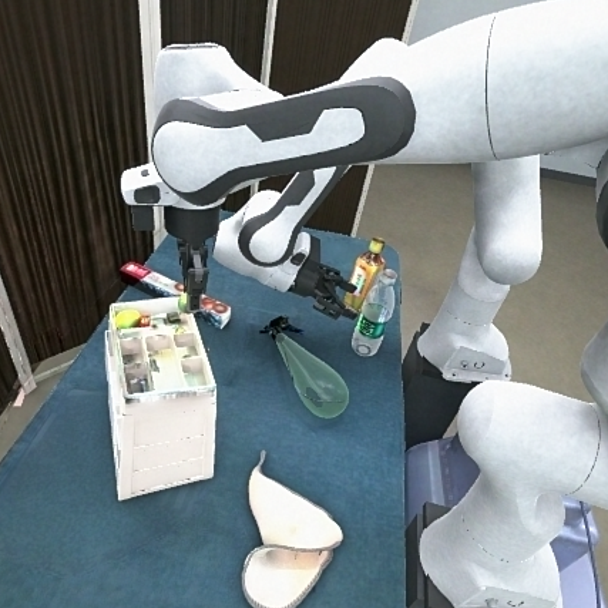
1. the depth at the white drawer organizer at pixel [173, 369] (metres)? Return JSON.
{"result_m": 0.712}
2. the depth at the clear water bottle at pixel [378, 296] (metres)? Return JSON.
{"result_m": 0.997}
3. the depth at the point at [157, 423] (metres)? Return JSON.
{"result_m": 0.670}
